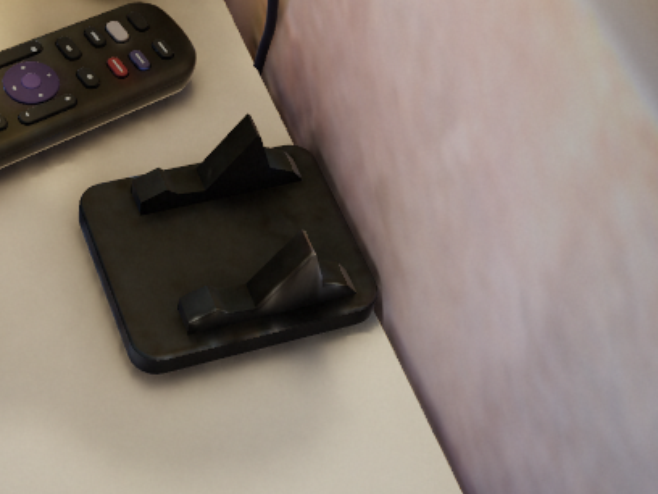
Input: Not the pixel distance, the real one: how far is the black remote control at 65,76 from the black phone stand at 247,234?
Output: about 0.111 m
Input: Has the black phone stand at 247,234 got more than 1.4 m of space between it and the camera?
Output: nope
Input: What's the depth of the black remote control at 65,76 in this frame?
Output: about 0.641 m
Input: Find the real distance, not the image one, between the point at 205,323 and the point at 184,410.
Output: about 0.036 m
